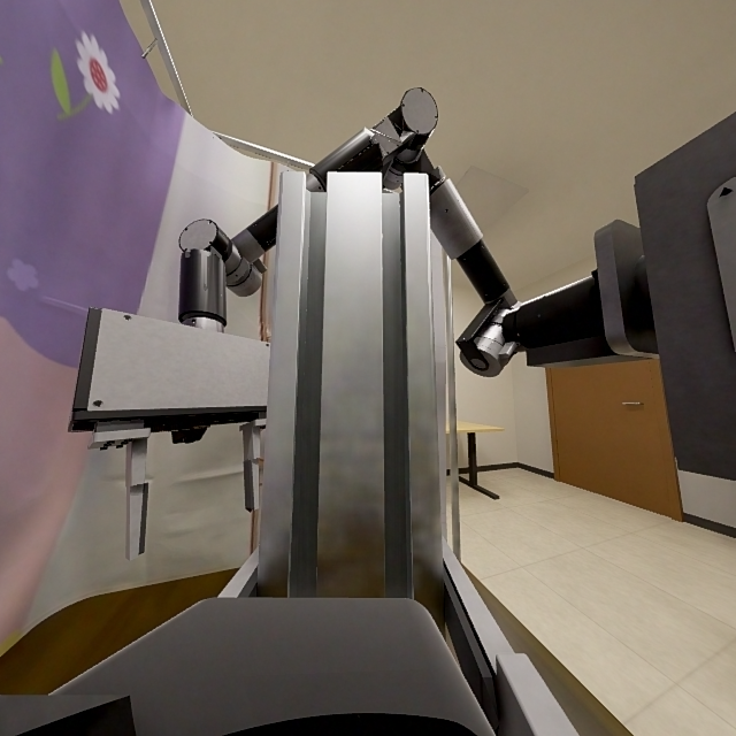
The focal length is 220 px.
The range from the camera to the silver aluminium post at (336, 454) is 7.4 cm.
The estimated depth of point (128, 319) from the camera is 17.3 cm.
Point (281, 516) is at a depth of 7.1 cm.
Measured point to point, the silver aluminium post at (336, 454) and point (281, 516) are 2.6 cm apart.
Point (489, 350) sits 40.8 cm from the camera.
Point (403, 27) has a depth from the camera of 104.9 cm.
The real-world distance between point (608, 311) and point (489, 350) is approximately 17.3 cm.
